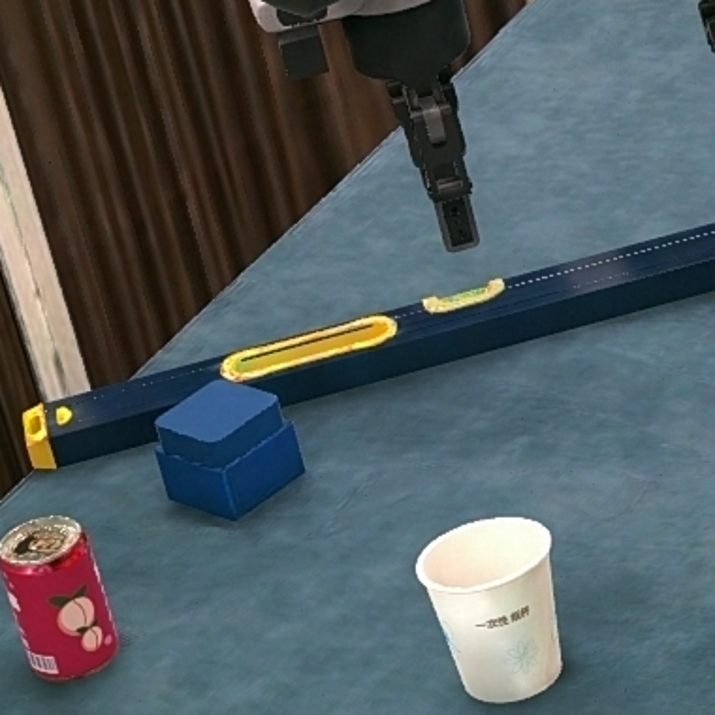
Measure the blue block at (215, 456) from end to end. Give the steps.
Actual span ~ 9.0 cm
Endpoints: (165, 490), (282, 412)
Span in pixels = sqrt((282 - 165)**2 + (490 - 412)**2) = 141 px
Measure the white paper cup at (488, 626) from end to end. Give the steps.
Actual span ~ 9.8 cm
Endpoints: (480, 521), (495, 701)
Span in pixels = sqrt((495 - 480)**2 + (701 - 521)**2) = 181 px
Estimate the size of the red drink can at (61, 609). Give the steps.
Actual span ~ 9.5 cm
Endpoints: (33, 519), (82, 678)
Span in pixels = sqrt((82 - 33)**2 + (678 - 519)**2) = 166 px
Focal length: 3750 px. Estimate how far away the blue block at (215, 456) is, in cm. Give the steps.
Depth = focal length * actual span / span in pixels = 3750 * 9.0 / 141 = 239.4 cm
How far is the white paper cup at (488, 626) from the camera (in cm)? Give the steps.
Depth = focal length * actual span / span in pixels = 3750 * 9.8 / 181 = 203.0 cm
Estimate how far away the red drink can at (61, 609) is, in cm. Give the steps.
Depth = focal length * actual span / span in pixels = 3750 * 9.5 / 166 = 214.6 cm
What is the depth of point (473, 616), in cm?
200.2
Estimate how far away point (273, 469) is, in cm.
227.6
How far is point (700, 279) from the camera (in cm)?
238.8
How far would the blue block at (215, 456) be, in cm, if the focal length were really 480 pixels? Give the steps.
Depth = focal length * actual span / span in pixels = 480 * 9.0 / 141 = 30.6 cm
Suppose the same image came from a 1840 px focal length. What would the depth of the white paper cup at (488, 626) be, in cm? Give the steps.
Depth = focal length * actual span / span in pixels = 1840 * 9.8 / 181 = 99.6 cm
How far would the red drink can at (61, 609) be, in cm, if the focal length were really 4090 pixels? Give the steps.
Depth = focal length * actual span / span in pixels = 4090 * 9.5 / 166 = 234.1 cm
